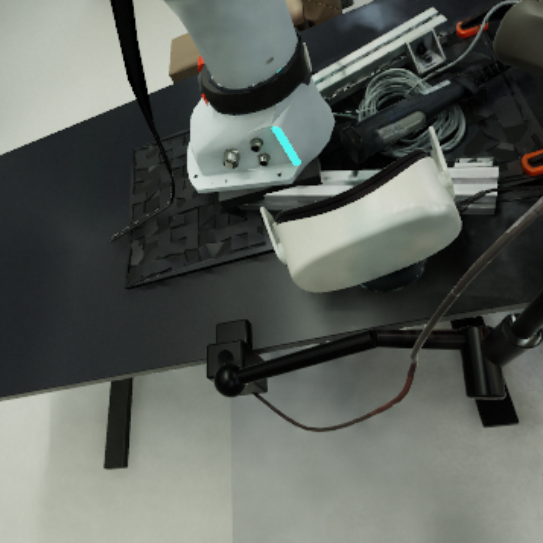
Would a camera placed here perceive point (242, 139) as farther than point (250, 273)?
No

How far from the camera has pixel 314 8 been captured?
956 mm

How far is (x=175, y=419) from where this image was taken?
1.362m

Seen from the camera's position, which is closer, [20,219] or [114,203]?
[114,203]

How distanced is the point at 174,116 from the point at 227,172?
296mm

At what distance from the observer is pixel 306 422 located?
1.253 meters

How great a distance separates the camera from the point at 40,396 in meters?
1.545

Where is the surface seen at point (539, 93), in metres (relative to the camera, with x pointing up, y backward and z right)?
(0.233, -0.658, 0.340)

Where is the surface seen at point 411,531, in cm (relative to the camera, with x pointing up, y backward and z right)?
(-57.3, -108.4, 29.7)

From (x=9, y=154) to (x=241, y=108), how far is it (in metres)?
0.737

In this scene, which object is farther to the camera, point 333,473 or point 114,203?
point 333,473

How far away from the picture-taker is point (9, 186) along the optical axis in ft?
3.138

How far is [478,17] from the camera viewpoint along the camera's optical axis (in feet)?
2.321

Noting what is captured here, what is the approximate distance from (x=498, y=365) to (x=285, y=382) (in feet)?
3.149

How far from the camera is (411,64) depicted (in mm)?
719

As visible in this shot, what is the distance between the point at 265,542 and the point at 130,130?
39.91 inches

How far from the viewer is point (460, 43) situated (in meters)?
0.722
